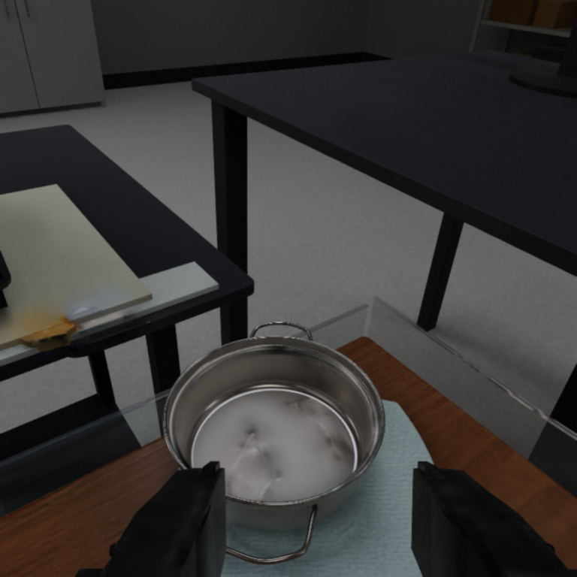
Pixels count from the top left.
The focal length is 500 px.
Q: camera to the point at (525, 305) distance pls
Give it in centimetres. Just the number.
A: 155.9
Q: I'd like the distance from the camera to the silver pot seen at (250, 417). Give it in centimetres. Just the number.
A: 25.9
Q: What depth would a depth sensor at the camera report for the point at (101, 477), in centimetres? Just the number.
A: 23.7
Q: How far from the camera would you say the point at (197, 312) is, in centimetres? Just the number.
A: 36.8
Q: Along the viewing direction, how far away is the point at (17, 332), in centimetres? Just the number.
A: 31.5
Q: The point at (58, 372) is less than 210 cm from camera, true? True or false?
A: true
